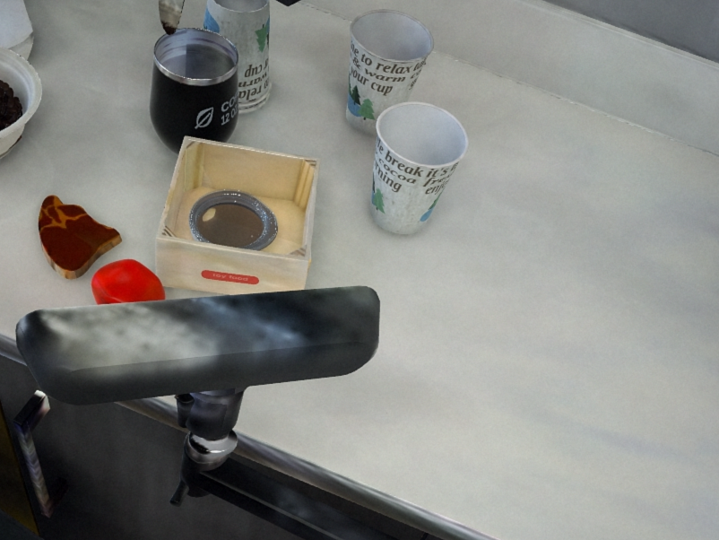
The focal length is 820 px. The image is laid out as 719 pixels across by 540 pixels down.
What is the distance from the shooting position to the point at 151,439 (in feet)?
2.51

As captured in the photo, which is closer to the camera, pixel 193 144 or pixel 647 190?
pixel 193 144

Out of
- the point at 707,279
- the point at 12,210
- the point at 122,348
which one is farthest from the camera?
the point at 707,279

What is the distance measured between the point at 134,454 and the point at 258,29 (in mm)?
446

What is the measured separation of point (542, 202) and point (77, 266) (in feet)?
1.62

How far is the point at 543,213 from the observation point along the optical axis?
90.4 cm

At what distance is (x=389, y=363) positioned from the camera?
741 mm

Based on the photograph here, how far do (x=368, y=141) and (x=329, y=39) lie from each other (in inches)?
7.25

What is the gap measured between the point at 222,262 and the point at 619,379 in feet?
1.27

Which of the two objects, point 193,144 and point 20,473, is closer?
point 193,144

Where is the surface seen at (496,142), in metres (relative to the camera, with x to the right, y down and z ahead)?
(0.160, -0.149, 0.965)

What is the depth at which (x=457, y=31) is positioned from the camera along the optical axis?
1.03 meters

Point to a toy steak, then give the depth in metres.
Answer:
(90, 239), 0.752 metres

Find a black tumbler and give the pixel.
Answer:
(180, 87)

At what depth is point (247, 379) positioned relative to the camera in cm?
38.9

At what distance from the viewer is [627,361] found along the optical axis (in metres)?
0.79

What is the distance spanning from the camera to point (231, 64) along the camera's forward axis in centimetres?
81.8

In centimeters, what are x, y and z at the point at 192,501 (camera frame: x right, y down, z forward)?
(-17.1, 23.7, 83.9)

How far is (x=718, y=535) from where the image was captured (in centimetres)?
69.3
